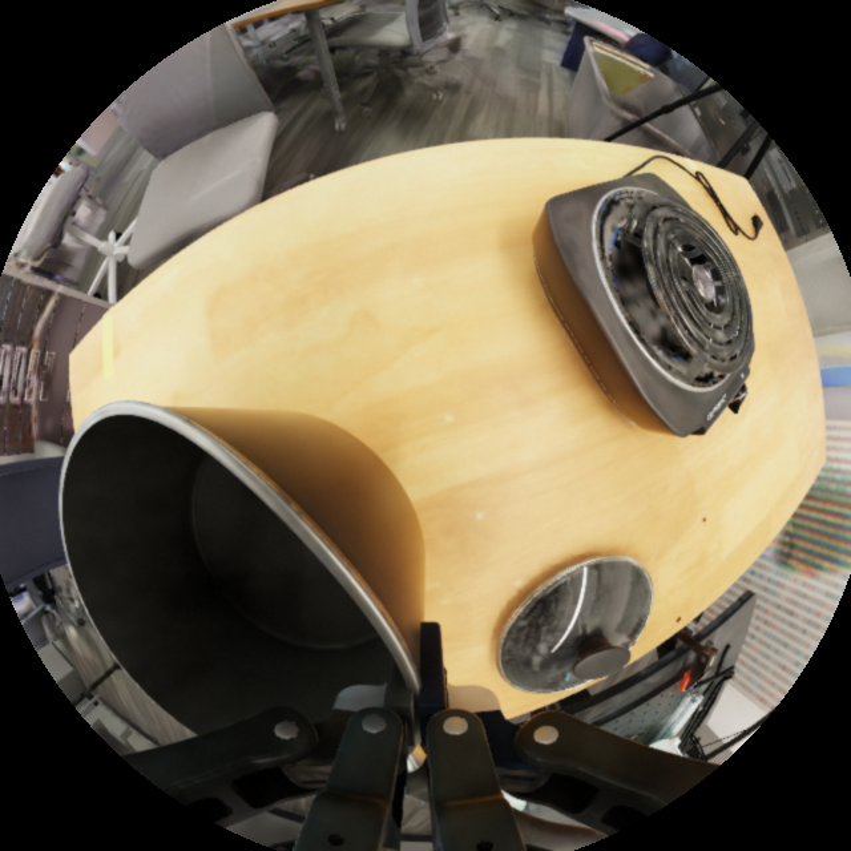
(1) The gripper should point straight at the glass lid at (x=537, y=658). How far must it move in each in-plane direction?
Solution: right by 99 millimeters, down by 132 millimeters
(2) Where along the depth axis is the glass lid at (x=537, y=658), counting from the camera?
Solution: roughly 202 millimeters
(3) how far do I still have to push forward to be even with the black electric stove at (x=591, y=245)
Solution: roughly 77 millimeters
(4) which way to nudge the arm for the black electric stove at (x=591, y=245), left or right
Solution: right
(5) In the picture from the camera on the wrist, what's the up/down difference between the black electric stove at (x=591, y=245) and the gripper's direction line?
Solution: up by 187 millimeters
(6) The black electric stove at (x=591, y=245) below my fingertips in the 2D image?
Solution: no
